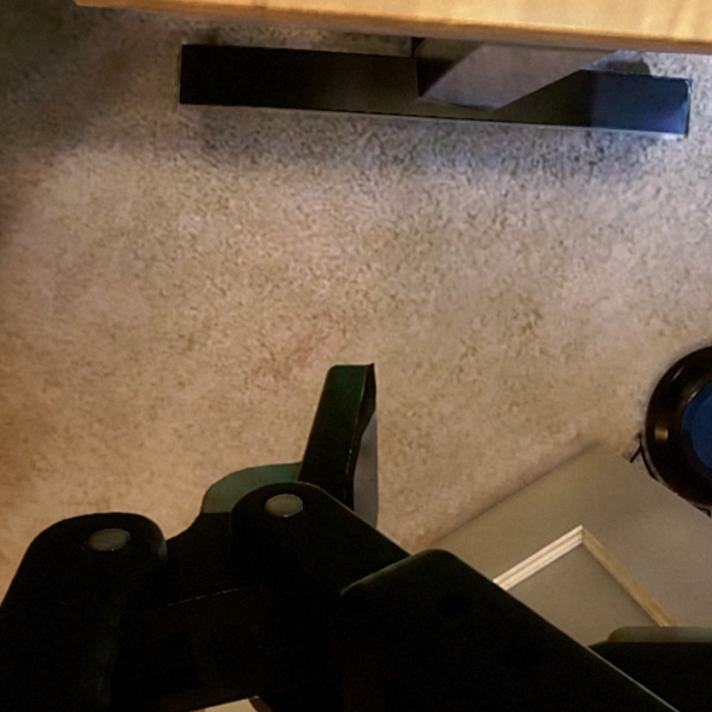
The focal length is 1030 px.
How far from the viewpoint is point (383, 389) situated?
1344 millimetres

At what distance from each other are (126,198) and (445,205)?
15.73 inches

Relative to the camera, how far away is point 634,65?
1310 millimetres

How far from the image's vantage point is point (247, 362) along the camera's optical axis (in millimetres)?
1328

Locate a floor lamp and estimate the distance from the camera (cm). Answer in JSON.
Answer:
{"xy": [705, 455], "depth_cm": 134.6}

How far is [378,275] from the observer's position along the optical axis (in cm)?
132.4

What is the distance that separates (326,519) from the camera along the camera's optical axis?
114mm

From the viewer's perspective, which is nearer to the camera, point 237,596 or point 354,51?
point 237,596

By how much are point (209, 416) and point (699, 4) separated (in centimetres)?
89.6

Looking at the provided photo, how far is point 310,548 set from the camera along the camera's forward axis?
4.28 inches

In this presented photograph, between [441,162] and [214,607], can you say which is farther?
[441,162]

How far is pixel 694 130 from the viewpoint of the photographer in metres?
1.326

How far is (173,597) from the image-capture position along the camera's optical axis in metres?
0.112

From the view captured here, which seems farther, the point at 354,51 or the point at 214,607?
the point at 354,51

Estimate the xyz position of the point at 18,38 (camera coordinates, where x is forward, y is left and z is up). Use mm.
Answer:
(1260, 405, 385)

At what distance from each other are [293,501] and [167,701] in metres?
0.025

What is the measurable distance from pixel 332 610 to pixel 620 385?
1.315m

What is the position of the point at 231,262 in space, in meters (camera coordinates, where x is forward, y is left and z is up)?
(1.310, 0.155, 0.119)
